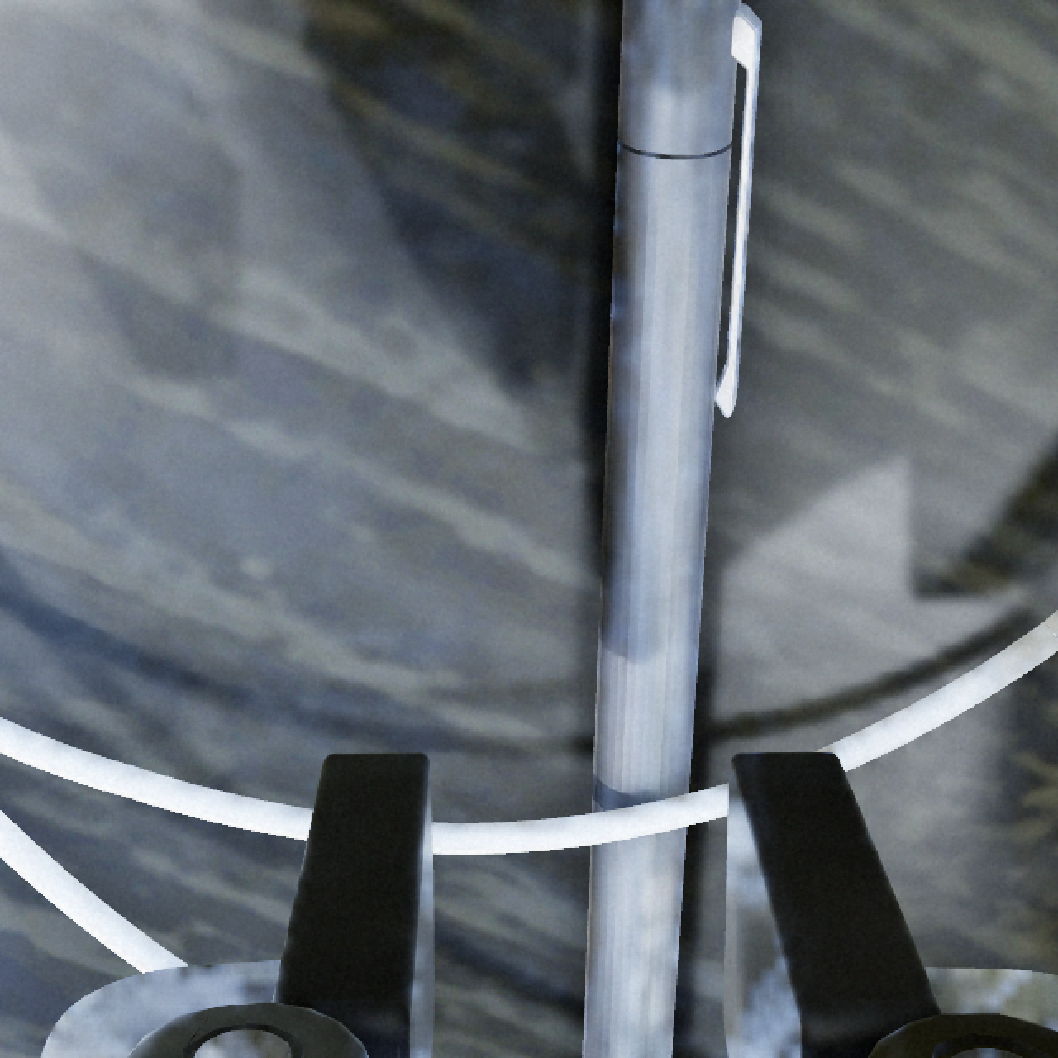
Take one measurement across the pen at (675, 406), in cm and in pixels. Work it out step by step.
True span ≈ 1.0 cm
Edge pixels: (608, 404), (733, 409)
Apparent span = √((733 - 608)² + (409 - 404)²) = 125 px
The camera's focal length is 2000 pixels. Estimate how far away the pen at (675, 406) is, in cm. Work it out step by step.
Depth = focal length × true span / apparent span = 2000 × 1.0 / 125 = 16.0 cm
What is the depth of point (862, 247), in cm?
16.4
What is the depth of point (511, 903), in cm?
19.6
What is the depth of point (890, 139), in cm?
16.0
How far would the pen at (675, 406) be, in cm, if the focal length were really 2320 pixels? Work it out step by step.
Depth = focal length × true span / apparent span = 2320 × 1.0 / 125 = 18.6 cm
